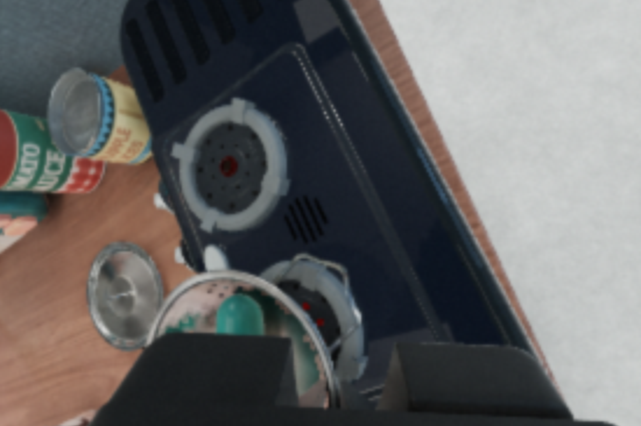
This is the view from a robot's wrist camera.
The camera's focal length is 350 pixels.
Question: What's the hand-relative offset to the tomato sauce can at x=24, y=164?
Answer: 24.5 cm to the left, 5.2 cm up and 15.4 cm forward

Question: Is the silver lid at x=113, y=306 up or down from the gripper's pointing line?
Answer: Down

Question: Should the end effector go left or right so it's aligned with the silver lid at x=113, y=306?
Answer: Left

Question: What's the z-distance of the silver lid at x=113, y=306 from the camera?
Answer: 32.4 cm

